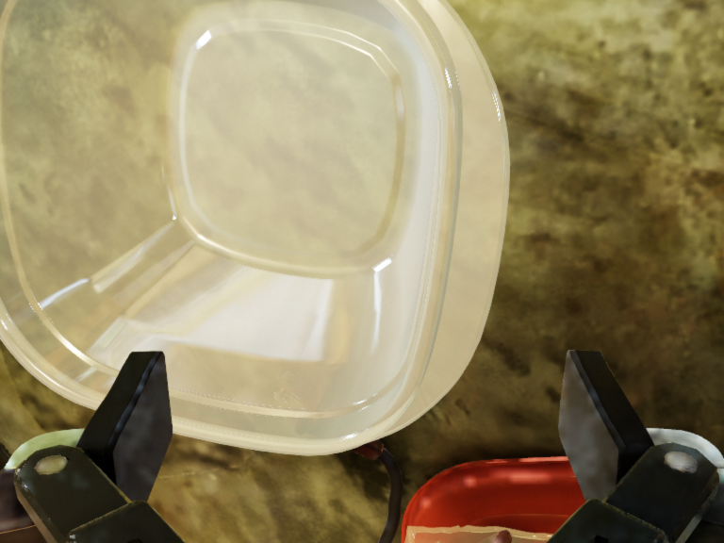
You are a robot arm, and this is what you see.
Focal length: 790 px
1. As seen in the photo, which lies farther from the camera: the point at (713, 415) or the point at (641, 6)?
point at (713, 415)
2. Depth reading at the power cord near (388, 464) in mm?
342
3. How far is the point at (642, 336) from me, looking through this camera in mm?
298
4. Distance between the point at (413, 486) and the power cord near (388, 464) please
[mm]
20
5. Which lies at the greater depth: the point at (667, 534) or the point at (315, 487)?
point at (315, 487)
